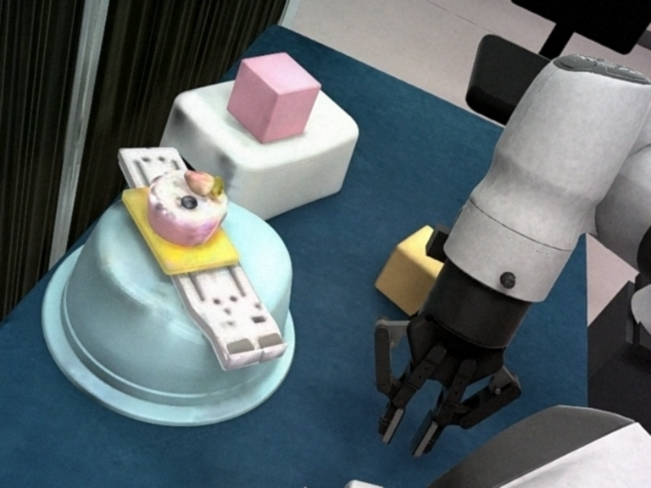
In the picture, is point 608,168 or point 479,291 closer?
point 608,168

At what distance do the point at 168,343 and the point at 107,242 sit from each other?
0.360 feet

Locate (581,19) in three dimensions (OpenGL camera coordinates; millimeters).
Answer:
(753, 658, -2242)

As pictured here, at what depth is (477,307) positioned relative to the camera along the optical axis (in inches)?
22.61

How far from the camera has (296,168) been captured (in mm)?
897

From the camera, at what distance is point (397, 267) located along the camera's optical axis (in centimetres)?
88.4

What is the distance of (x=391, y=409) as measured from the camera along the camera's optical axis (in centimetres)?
64.2

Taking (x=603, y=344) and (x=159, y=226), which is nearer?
(x=159, y=226)

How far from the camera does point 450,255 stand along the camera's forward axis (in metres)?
0.584

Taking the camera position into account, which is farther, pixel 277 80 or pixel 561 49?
pixel 561 49

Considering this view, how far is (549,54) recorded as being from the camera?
2.377 metres

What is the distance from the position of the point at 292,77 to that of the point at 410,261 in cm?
24.9

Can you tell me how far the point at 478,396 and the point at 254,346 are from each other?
0.633 ft

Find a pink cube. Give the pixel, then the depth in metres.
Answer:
(282, 112), 0.865 metres

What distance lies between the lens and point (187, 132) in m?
0.878

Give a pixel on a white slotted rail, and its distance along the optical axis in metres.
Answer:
[231,291], 0.671 metres

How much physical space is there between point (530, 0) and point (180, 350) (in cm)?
192.6

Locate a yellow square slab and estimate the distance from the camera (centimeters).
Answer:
(191, 260), 66.3 centimeters

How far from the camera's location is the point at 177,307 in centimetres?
66.0

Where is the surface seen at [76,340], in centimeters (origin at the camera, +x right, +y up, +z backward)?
(-22.7, -8.8, -69.5)
